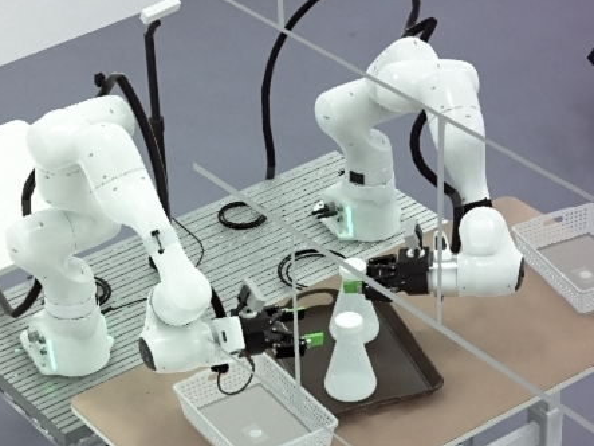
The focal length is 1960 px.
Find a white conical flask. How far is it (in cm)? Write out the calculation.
Location: (358, 379)
Endpoints: (328, 366), (371, 366)
Span in pixels = 371 - 328 = 43 px
True span ≈ 8.4 cm
Depth = focal length × true span / span in pixels = 1960 × 8.4 / 43 = 382.9 cm
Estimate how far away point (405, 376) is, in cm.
397.6
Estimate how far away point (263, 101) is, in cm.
482.9
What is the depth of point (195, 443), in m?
3.857
